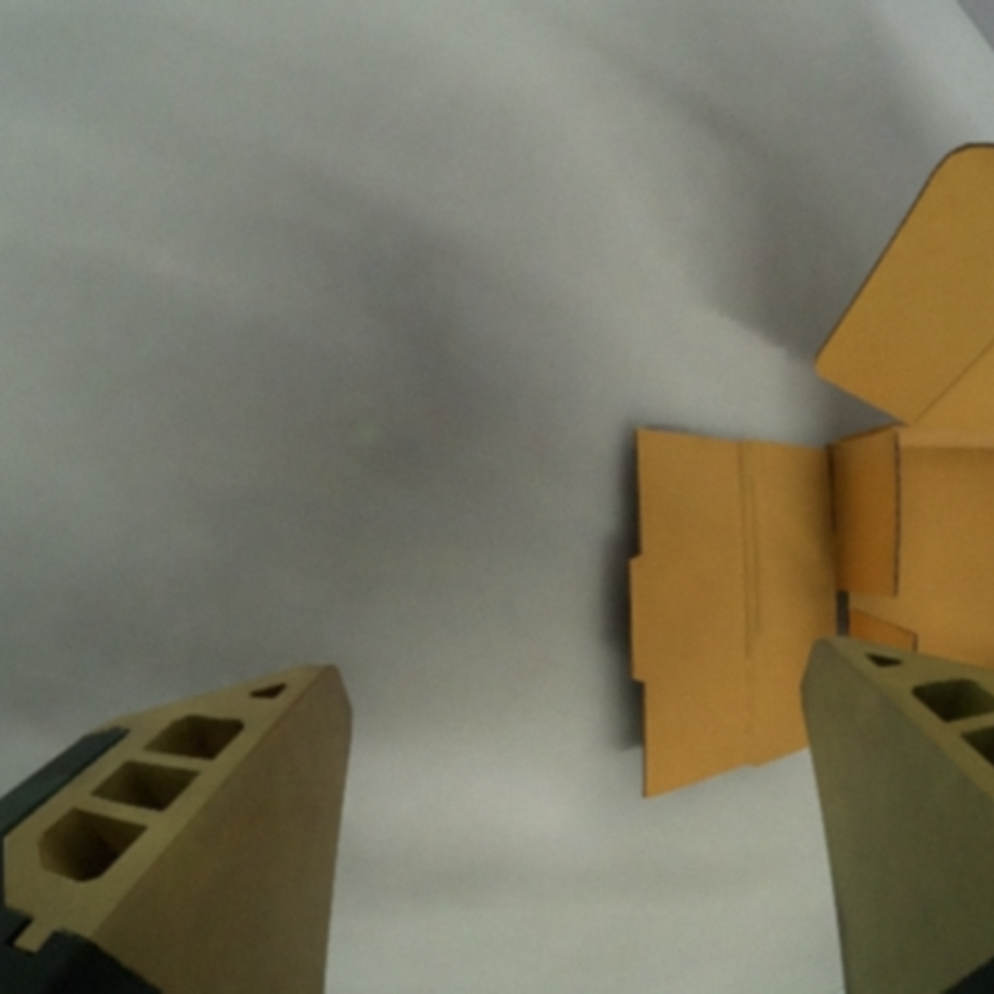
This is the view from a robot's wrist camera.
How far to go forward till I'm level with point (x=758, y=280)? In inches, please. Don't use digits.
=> Five inches.
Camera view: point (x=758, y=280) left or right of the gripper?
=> Right.
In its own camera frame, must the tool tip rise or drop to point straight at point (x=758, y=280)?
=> Up.
